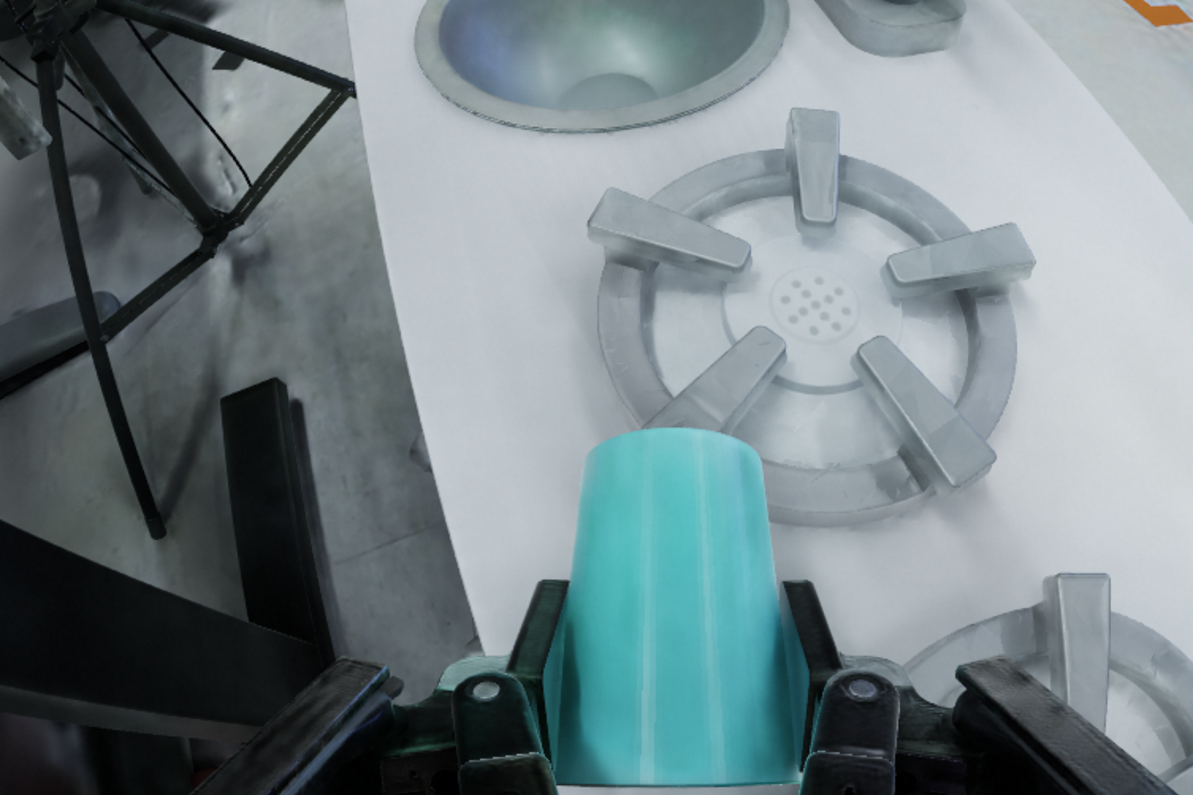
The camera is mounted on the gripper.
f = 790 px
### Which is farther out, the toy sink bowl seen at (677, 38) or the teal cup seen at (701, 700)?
The toy sink bowl

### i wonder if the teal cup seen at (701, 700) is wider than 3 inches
No

